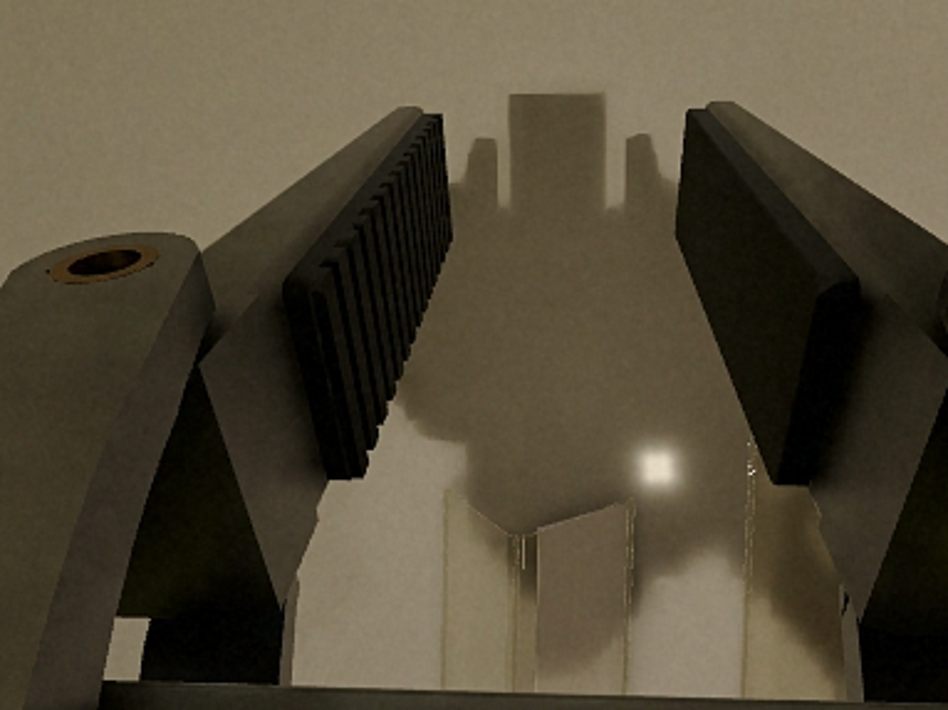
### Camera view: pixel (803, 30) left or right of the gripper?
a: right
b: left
a

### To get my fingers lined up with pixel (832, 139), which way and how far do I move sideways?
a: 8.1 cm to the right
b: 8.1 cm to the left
a

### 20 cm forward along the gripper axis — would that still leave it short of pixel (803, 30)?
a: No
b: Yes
a

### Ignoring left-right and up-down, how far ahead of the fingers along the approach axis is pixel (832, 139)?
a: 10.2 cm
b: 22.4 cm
a

